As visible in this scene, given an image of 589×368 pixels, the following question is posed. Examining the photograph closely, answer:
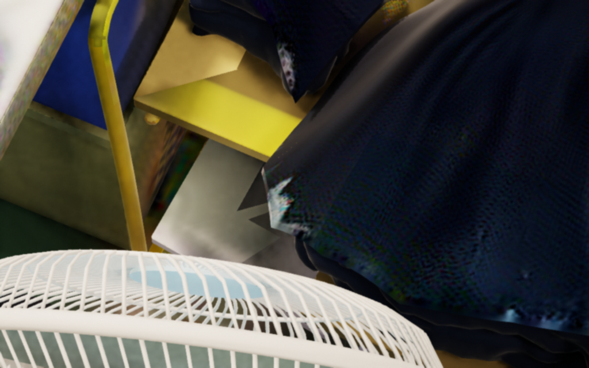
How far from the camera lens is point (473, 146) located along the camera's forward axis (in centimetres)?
159.0

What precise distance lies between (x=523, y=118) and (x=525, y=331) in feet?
0.644

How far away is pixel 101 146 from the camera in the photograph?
6.652 ft

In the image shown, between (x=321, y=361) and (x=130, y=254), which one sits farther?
(x=130, y=254)

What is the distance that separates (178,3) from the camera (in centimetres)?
205.9

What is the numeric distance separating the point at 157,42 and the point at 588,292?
716 millimetres

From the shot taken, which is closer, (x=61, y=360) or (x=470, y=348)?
(x=61, y=360)

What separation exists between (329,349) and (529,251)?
17.85 inches

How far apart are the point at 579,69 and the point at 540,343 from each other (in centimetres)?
25.2

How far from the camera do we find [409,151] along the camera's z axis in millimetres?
1602

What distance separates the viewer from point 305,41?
175.7 centimetres

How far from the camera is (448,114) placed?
1.613 metres

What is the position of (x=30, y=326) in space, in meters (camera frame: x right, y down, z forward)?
(-0.164, 0.089, 1.109)

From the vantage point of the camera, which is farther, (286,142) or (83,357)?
(286,142)

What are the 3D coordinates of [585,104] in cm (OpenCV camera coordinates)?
(25.9, -7.1, 158.1)

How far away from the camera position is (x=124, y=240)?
2266mm

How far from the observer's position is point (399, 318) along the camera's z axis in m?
1.224
